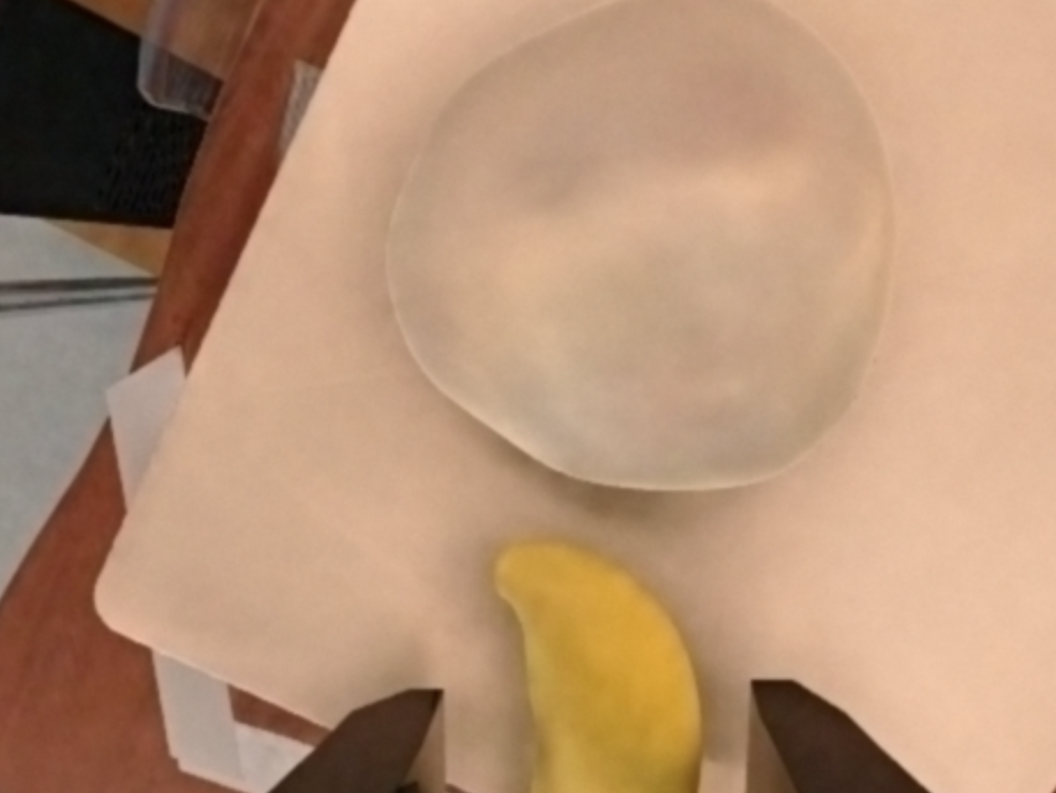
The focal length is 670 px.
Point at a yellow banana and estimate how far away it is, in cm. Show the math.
Pixel: (611, 699)
Endpoints: (536, 719), (697, 700)
Span in pixels = √((697 - 536)² + (719 - 700)²) = 162 px
Real span ≈ 2.1 cm
Depth = focal length · real span / span in pixels = 670 · 2.1 / 162 = 8.7 cm
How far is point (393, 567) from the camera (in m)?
0.102
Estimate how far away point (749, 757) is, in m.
0.098
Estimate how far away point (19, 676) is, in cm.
21.4
